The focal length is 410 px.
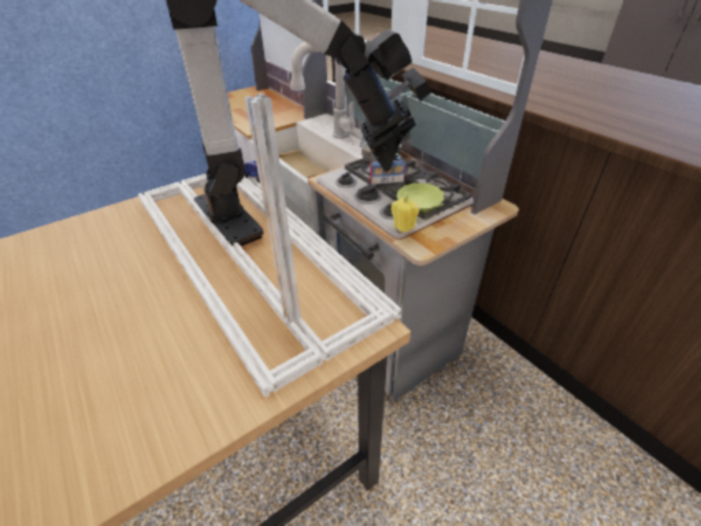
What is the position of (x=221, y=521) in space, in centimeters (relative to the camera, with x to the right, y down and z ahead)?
(-28.3, 56.4, 89.7)

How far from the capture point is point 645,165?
755mm

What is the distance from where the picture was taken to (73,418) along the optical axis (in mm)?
516

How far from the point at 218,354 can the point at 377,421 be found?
1.093ft

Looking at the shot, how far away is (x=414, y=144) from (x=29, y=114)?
111.5 centimetres

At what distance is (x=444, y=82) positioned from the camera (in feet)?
3.413

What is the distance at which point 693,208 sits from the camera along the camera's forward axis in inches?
28.39

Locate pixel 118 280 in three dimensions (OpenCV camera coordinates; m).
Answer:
(-0.403, 0.030, 0.713)

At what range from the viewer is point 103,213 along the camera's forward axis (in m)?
0.876

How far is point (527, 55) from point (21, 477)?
3.005 feet

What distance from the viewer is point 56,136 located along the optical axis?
1.259 meters

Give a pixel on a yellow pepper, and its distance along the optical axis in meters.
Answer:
(407, 213), 0.739 meters

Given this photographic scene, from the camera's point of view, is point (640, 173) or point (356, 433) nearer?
point (640, 173)

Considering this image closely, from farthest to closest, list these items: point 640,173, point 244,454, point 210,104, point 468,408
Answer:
point 468,408, point 244,454, point 640,173, point 210,104

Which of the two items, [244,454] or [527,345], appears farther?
[527,345]

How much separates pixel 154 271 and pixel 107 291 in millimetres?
78

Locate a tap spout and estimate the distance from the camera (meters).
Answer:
(297,65), 0.995 meters

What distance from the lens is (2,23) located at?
1.065 meters

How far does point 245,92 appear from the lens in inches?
57.39
